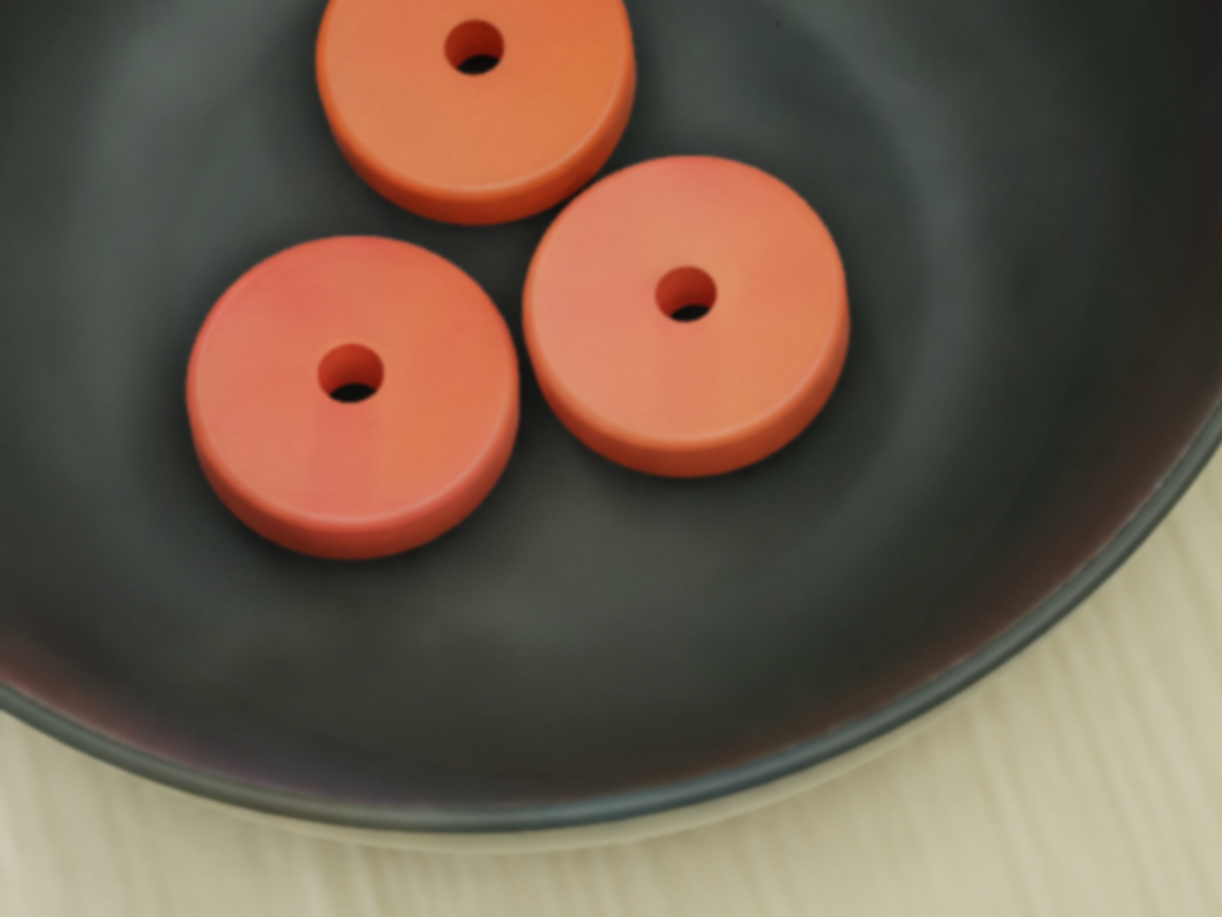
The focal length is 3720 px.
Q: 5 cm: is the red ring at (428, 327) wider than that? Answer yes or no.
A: No.
